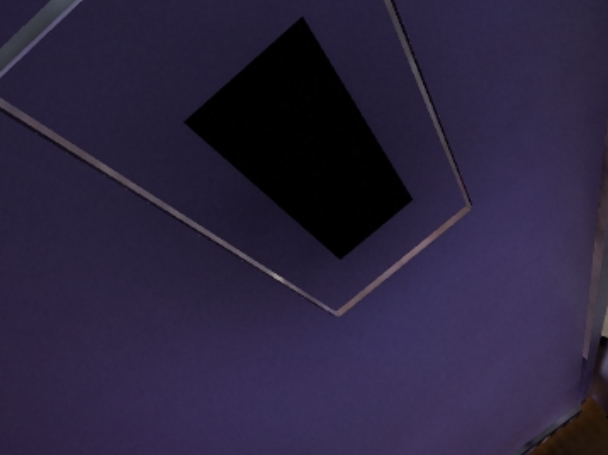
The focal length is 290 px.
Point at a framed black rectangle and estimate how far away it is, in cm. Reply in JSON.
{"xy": [265, 121], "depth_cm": 7.4}
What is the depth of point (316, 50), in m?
0.070
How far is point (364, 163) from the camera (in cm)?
9.3
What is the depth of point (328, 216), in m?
0.098
